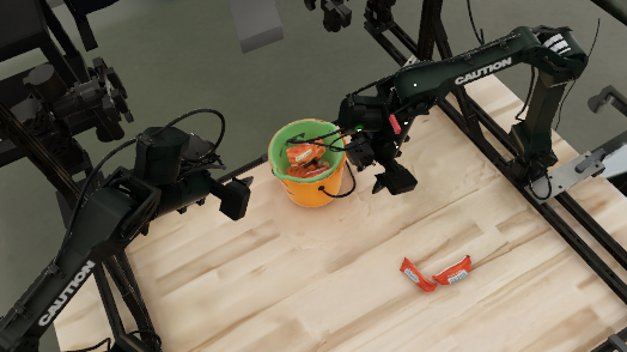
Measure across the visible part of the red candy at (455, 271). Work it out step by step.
Real size ≈ 8.4 cm
Endpoints: (438, 282), (471, 262)
Size in pixels = √((471 − 438)² + (282 − 262)²) = 39 px
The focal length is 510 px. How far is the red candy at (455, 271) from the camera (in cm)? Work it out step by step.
Depth = focal length × real size ÷ size in pixels = 510 × 8.4 ÷ 39 = 109.8 cm
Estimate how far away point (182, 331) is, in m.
1.06
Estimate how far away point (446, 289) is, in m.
1.05
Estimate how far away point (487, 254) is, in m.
1.08
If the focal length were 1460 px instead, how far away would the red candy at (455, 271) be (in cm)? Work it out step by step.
Depth = focal length × real size ÷ size in pixels = 1460 × 8.4 ÷ 39 = 314.5 cm
